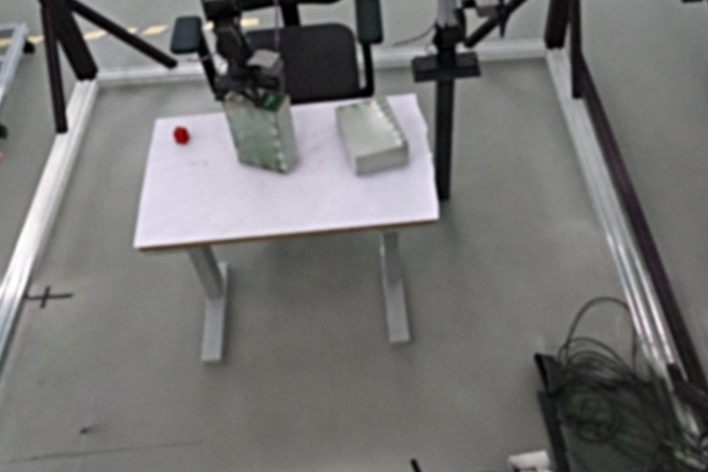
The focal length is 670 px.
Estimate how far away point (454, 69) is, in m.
2.082
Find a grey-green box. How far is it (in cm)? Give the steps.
Pixel: (263, 145)
Opposite edges: (232, 137), (293, 127)
Size in pixels = sqrt((293 - 232)**2 + (137 - 127)**2) = 62 px
Real size ~ 17.1 cm
Distance = focal length * real size / size in pixels = 670 * 17.1 / 62 = 184.8 cm
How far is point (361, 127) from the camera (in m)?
1.851
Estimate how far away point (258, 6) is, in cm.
250.5
